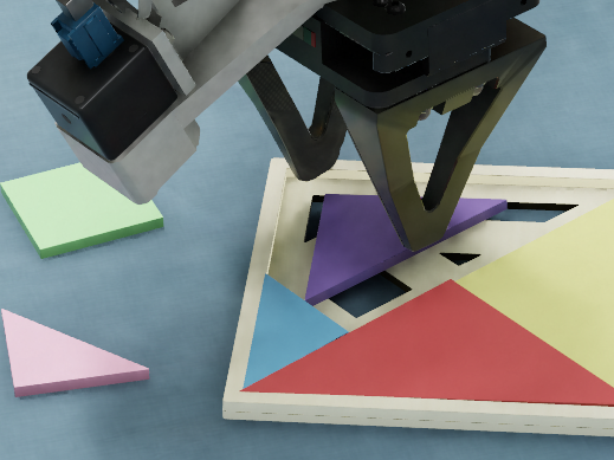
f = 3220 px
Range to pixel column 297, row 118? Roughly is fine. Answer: approx. 104cm
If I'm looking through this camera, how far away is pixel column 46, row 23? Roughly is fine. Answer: approx. 117cm
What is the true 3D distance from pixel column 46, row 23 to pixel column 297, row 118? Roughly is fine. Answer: approx. 16cm
